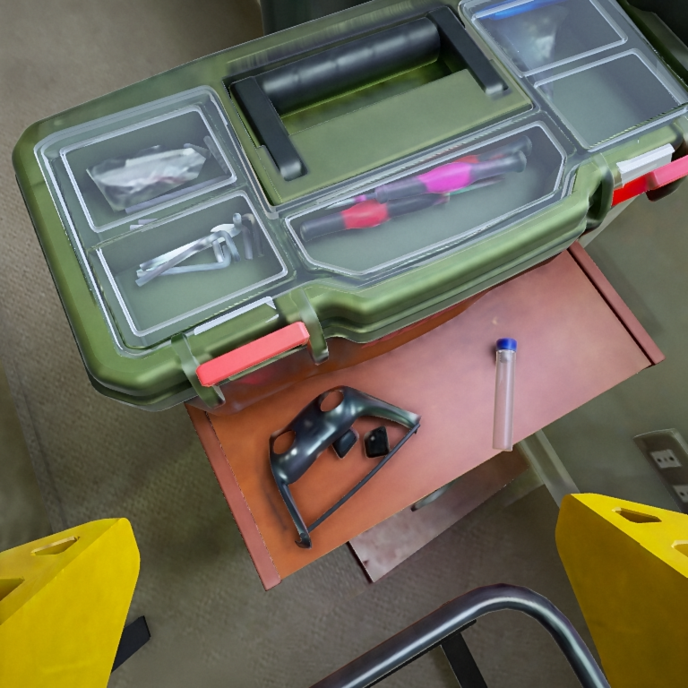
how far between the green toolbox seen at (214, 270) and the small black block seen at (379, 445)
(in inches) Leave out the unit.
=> 9
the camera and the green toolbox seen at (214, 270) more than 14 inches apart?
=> No.
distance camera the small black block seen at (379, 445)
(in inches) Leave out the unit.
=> 16
